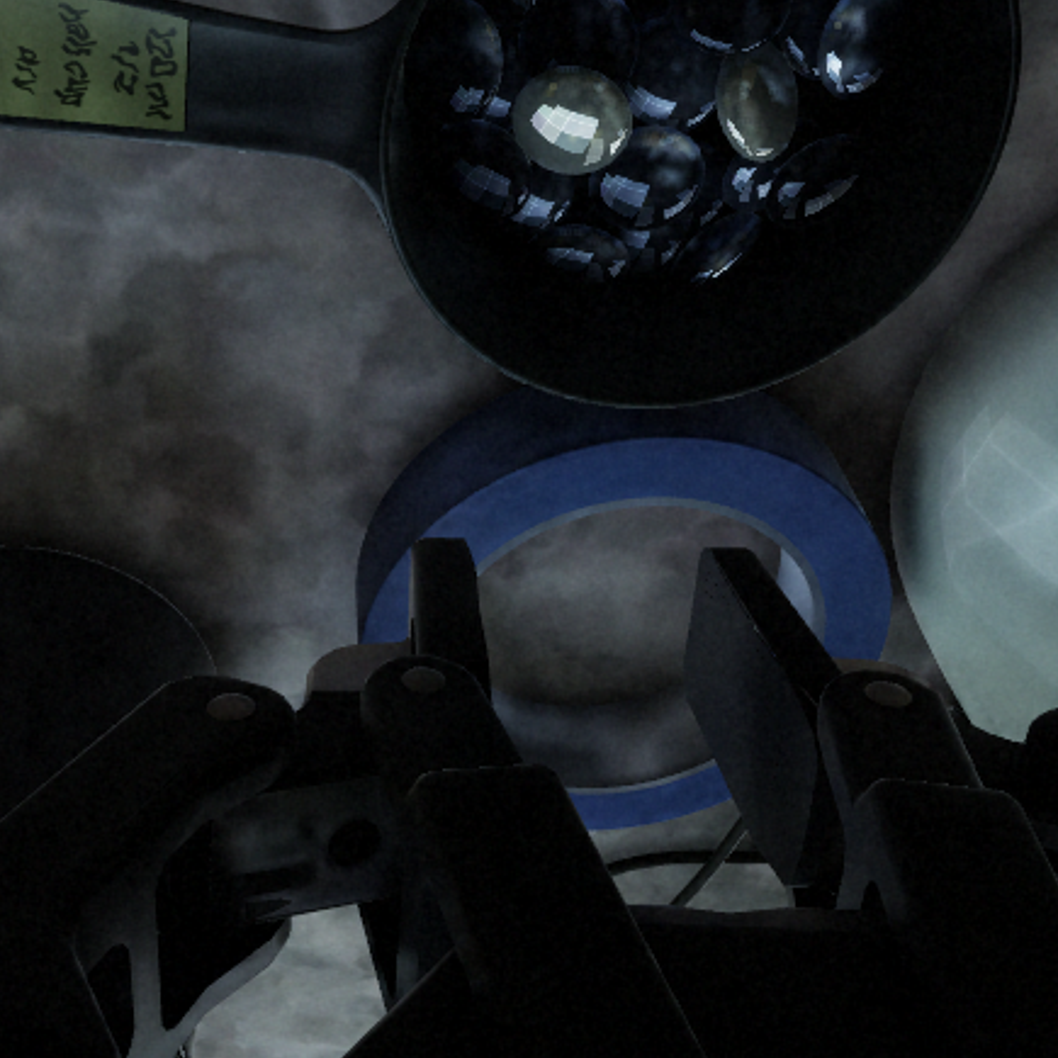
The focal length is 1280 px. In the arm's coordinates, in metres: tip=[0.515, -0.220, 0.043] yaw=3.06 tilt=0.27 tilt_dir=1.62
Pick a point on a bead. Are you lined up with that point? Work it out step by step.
Bead: pixel (490, 176)
Going straight down, the gripper lands at: (505, 315)
Offset right in the picture ≈ -0.009 m
Offset up in the picture ≈ 0.035 m
Picture right, in the arm's axes = (cos(yaw), sin(yaw)) = (cos(3.06), sin(3.06)) = (-0.997, 0.082)
Picture up, in the arm's axes = (-sin(yaw), cos(yaw)) = (-0.082, -0.997)
Move = offset right × picture right + offset up × picture up = -0.009 × (-0.997, 0.082) + 0.035 × (-0.082, -0.997) = (0.006, -0.036) m
Goal = tip + move = (0.515, -0.220) + (0.006, -0.036) = (0.521, -0.256) m
Distance to move = √(0.006² + (-0.036)²) = 0.036 m
Lined up (within 0.02 m)? 0.036 ≥ 0.02, so no
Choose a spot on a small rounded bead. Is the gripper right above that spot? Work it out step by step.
Small rounded bead: pixel (594, 120)
Going straight down, the gripper lands at: (505, 315)
Offset right in the picture ≈ 0.005 m
Offset up in the picture ≈ 0.046 m
Picture right, in the arm's axes = (cos(yaw), sin(yaw)) = (cos(3.06), sin(3.06)) = (-0.997, 0.082)
Picture up, in the arm's axes = (-sin(yaw), cos(yaw)) = (-0.082, -0.997)
Move = offset right × picture right + offset up × picture up = 0.005 × (-0.997, 0.082) + 0.046 × (-0.082, -0.997) = (-0.009, -0.045) m
Goal = tip + move = (0.515, -0.220) + (-0.009, -0.045) = (0.506, -0.265) m
Distance to move = √((-0.009)² + (-0.045)²) = 0.046 m
Lined up (within 0.02 m)? 0.046 ≥ 0.02, so no
